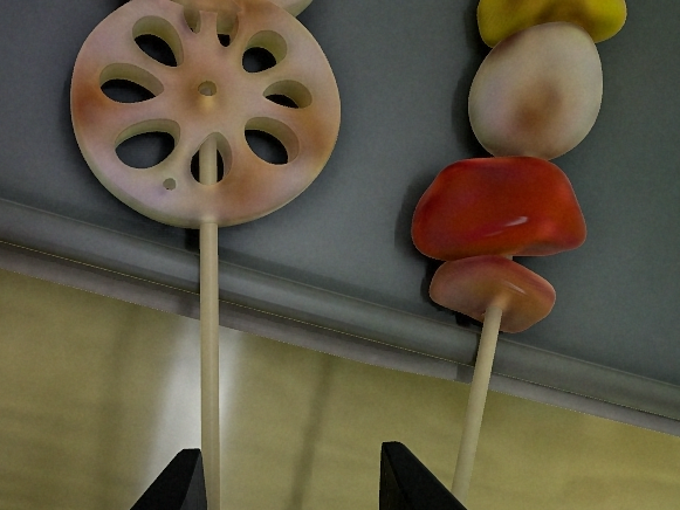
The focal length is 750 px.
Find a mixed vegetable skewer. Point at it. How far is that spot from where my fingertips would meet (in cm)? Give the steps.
Where the fingertips would meet: at (292, 475), depth ≈ 11.6 cm
Mixed vegetable skewer: at (481, 211), depth ≈ 16.2 cm
Forward = object depth - fingertip depth = 16.2 - 11.6 = 4.6 cm
Right of the fingertips ≈ 4.0 cm
Down from the fingertips ≈ -4.5 cm
Distance = sqrt(forward^2 + right^2 + down^2) = sqrt(4.6^2 + 4.0^2 + (-4.5)^2) = 7.6 cm
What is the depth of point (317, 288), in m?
0.166
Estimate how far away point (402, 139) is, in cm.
18.5
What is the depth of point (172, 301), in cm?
16.7
